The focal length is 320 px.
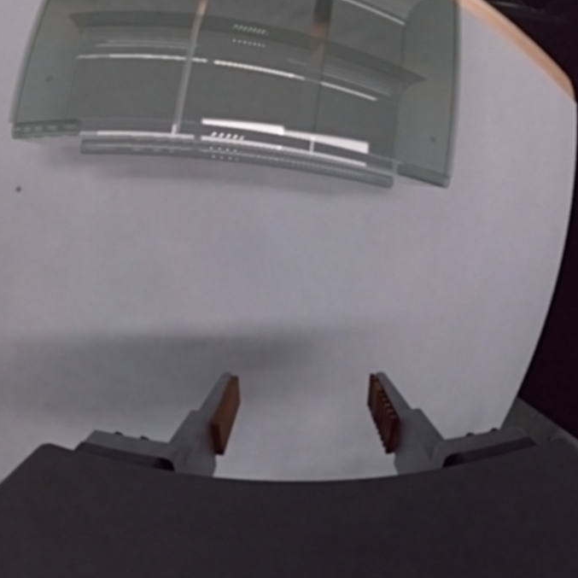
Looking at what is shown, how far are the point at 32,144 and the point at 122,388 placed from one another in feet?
0.47

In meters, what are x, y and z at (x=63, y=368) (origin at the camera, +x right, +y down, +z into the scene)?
(-0.130, 0.046, 0.148)

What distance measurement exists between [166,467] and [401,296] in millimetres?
174

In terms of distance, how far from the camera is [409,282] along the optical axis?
0.20 metres

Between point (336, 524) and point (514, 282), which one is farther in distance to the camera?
point (514, 282)

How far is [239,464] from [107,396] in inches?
4.13

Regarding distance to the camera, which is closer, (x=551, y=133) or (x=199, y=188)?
(x=199, y=188)

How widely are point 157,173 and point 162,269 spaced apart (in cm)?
4.7

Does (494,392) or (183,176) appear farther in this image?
(494,392)

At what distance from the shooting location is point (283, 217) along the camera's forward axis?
0.16m

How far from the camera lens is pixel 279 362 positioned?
187 mm

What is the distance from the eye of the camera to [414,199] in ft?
0.59

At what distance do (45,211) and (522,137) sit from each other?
0.33 m

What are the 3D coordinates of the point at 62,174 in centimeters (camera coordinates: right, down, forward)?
(-11.0, -5.5, 12.1)

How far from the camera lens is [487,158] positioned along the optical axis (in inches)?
7.42

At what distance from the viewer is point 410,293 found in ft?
0.66

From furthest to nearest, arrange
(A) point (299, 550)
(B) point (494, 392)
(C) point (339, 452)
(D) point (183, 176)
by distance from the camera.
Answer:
(B) point (494, 392)
(C) point (339, 452)
(D) point (183, 176)
(A) point (299, 550)

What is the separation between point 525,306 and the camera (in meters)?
0.26

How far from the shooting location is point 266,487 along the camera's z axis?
0.164 ft

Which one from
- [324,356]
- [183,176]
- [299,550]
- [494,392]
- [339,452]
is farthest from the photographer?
[494,392]

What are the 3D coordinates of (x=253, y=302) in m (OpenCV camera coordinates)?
(-0.019, 0.007, 0.171)

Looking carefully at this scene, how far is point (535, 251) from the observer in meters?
0.24

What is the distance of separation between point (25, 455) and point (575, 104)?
23.80 inches
